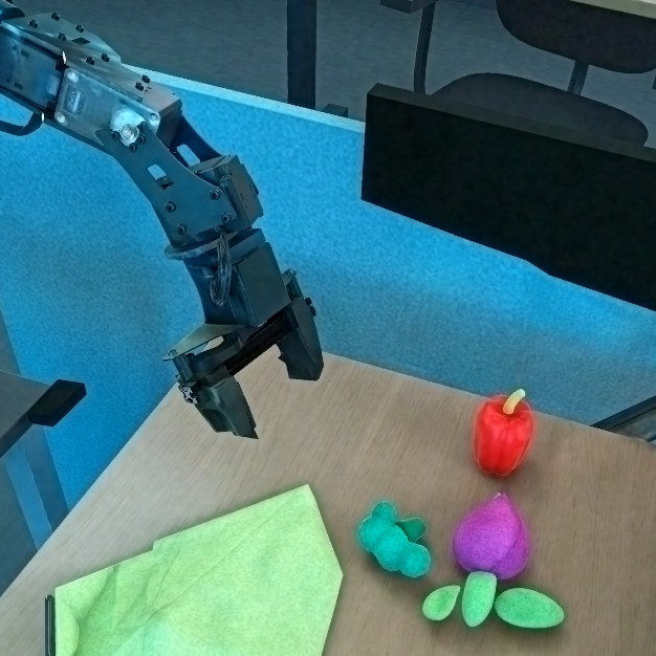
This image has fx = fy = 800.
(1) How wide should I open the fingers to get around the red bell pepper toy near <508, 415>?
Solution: 48 millimetres
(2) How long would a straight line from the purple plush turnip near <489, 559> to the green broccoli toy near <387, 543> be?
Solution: 72 millimetres
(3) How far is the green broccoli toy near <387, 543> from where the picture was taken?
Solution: 549 millimetres
